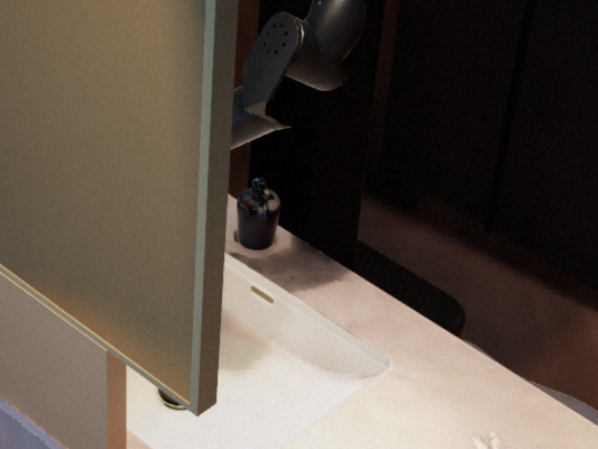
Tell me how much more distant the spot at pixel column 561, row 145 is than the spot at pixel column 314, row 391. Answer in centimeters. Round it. Estimated 118 centimetres.
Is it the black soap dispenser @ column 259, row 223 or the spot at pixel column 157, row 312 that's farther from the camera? I'd go with the black soap dispenser @ column 259, row 223.
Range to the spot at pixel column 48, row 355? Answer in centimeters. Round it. Close to 204 centimetres.
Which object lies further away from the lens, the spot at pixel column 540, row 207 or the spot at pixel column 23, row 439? I think the spot at pixel column 540, row 207.
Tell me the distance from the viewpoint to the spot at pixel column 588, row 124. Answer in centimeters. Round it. I'd say 349 centimetres.
